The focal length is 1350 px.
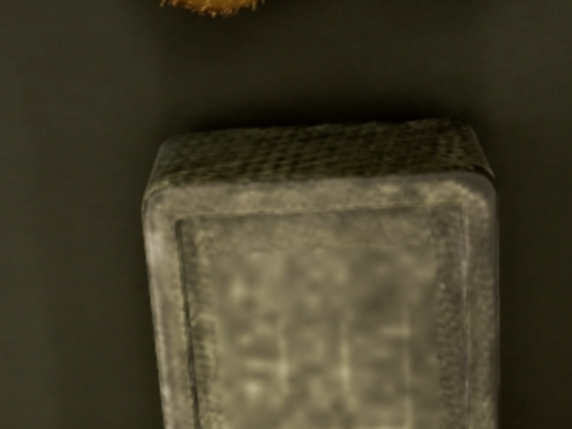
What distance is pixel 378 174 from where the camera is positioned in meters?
0.188

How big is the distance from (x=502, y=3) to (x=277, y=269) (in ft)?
0.187

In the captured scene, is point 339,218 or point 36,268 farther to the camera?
point 36,268

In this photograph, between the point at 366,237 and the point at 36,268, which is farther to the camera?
the point at 36,268

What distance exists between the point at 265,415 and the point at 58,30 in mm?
69

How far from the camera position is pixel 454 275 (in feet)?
0.634

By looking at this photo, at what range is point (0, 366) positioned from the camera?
23.3cm

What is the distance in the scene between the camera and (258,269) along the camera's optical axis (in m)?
0.194

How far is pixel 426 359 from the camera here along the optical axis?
0.198m

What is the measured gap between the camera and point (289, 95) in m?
0.217

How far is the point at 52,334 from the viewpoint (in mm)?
231

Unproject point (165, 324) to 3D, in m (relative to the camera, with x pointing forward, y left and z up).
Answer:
(0.196, 0.017, -0.016)

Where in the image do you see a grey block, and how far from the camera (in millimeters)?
(303, 310), 196 millimeters

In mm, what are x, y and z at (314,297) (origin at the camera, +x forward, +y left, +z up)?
(195, -4, -12)

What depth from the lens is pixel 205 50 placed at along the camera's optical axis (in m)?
0.215

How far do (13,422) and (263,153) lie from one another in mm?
73
